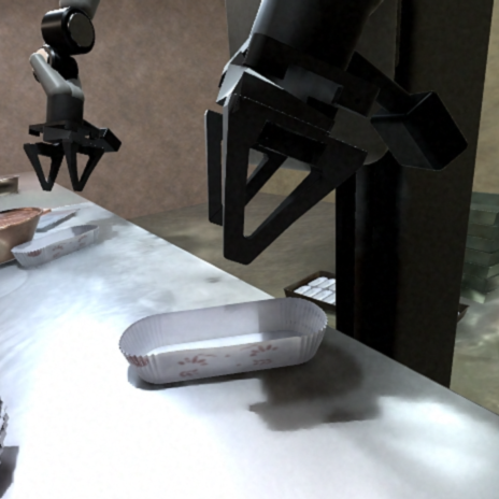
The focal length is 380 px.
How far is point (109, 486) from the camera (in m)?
0.191
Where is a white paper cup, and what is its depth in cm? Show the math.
Position in the image: (283, 321)
Opposite edges: (122, 354), (326, 325)
Apparent size = sqrt((326 - 122)^2 + (354 - 325)^2) = 206 px
Actual size ≈ 15.3 cm
Distance = focal length * actual size / apparent size = 380 * 15.3 / 206 = 28.2 cm
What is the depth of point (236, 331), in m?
0.311
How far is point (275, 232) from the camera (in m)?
0.193
